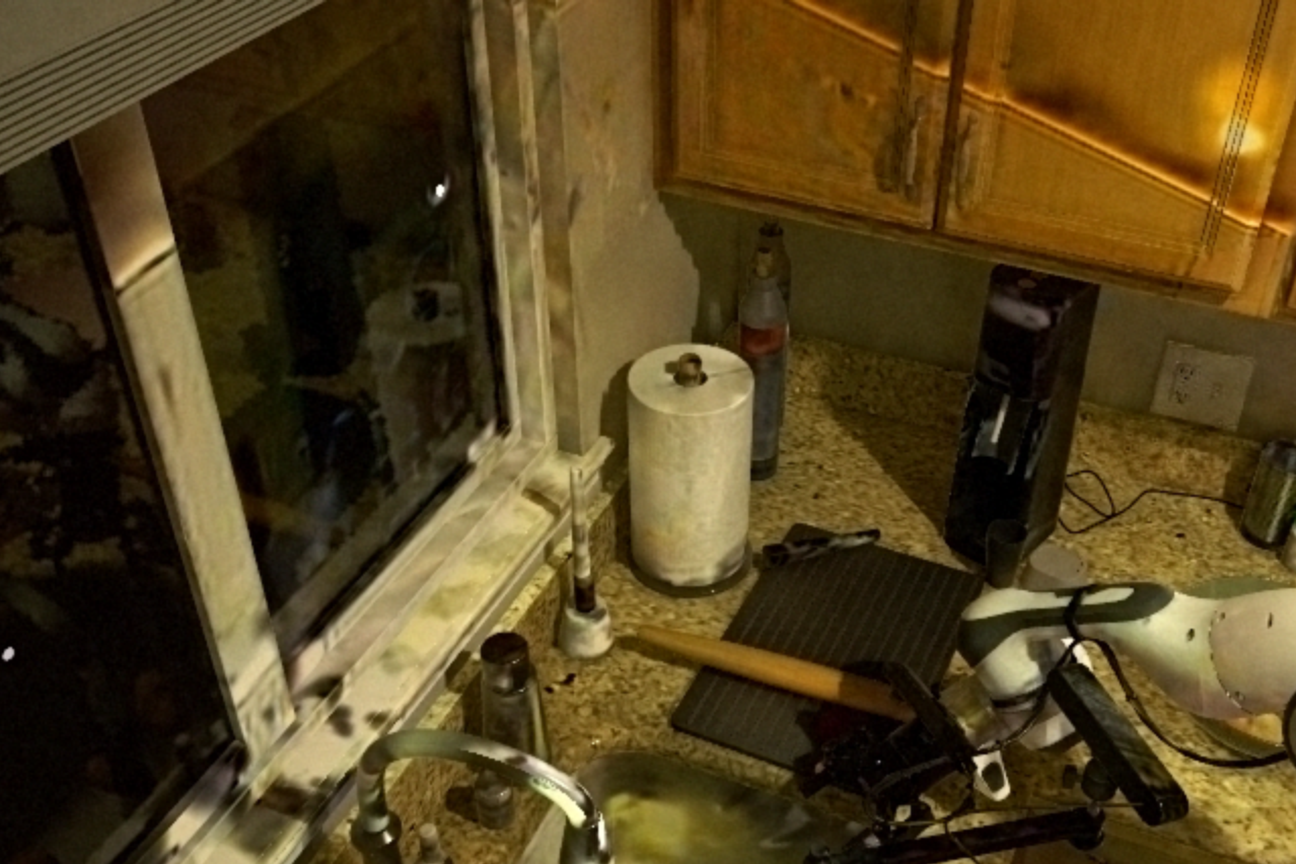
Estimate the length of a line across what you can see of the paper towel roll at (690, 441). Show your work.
True size ≈ 32.2 cm
Opposite edges: (690, 344), (690, 586)
Size in pixels = 586 - 344 = 242 px
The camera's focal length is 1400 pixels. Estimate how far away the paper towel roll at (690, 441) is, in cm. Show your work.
Depth = focal length × true size / size in pixels = 1400 × 32.2 / 242 = 186.3 cm
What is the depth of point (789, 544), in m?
1.914
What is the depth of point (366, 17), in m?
1.272
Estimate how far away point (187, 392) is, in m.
1.124
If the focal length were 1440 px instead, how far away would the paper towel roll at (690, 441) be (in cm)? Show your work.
Depth = focal length × true size / size in pixels = 1440 × 32.2 / 242 = 191.6 cm
